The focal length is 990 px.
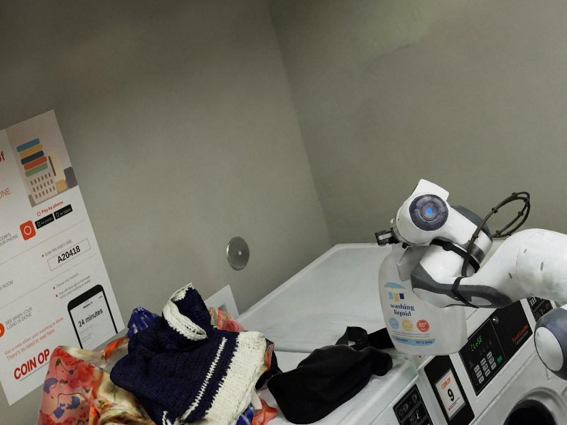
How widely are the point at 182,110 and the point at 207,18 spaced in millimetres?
309

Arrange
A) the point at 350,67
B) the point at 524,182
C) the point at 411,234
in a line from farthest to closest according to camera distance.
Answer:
the point at 350,67
the point at 524,182
the point at 411,234

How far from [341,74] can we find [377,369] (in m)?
1.19

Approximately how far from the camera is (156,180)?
2743 millimetres

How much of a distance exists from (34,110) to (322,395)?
991 mm

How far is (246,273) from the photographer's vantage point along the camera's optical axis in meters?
3.04

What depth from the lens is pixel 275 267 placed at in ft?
10.34

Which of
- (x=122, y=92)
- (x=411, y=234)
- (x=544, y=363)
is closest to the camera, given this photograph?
(x=544, y=363)

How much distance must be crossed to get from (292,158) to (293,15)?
459 millimetres

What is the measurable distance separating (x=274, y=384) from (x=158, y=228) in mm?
758

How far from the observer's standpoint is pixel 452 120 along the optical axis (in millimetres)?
2928

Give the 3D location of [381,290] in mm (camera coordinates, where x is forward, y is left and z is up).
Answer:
(2148, -211, -168)

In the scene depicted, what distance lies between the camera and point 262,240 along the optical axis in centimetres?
310.3

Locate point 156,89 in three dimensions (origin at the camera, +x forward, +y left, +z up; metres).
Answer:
(2.756, 0.354, 0.344)

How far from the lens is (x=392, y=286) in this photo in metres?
2.12

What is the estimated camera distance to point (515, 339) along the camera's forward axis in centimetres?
261.9

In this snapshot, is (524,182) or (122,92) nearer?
(122,92)

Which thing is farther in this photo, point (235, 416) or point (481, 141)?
point (481, 141)

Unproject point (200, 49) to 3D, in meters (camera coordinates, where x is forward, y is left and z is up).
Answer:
(2.910, 0.243, 0.478)

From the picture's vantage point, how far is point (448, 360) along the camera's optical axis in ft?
7.84

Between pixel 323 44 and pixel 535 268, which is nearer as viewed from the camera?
pixel 535 268

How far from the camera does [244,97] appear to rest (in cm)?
306.0

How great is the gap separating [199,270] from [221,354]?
84.2cm
